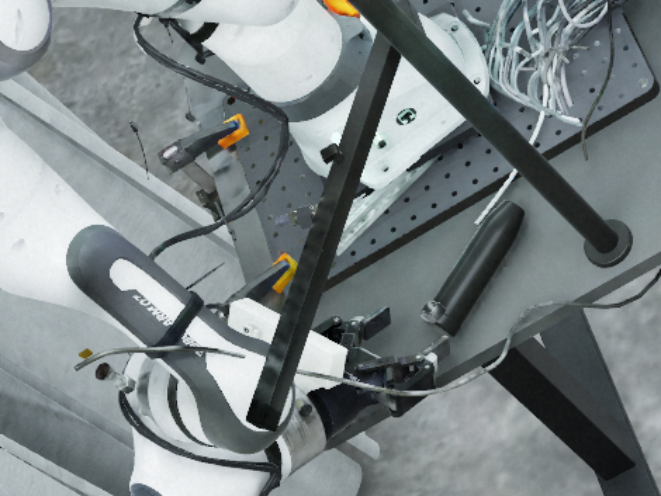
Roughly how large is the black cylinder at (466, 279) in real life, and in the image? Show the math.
Real span ≈ 15.2 cm
Opposite edges: (434, 328), (516, 205)
Span in the image = √((516 - 434)² + (328 - 205)²) = 148 px
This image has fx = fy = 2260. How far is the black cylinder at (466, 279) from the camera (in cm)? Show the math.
Depth = focal length · real span / span in the image = 2260 · 15.2 / 148 = 232.1 cm
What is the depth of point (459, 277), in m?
2.271
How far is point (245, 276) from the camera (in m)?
2.455
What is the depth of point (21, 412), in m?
2.632
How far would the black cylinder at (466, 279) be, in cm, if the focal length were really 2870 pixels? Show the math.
Depth = focal length · real span / span in the image = 2870 · 15.2 / 148 = 294.8 cm
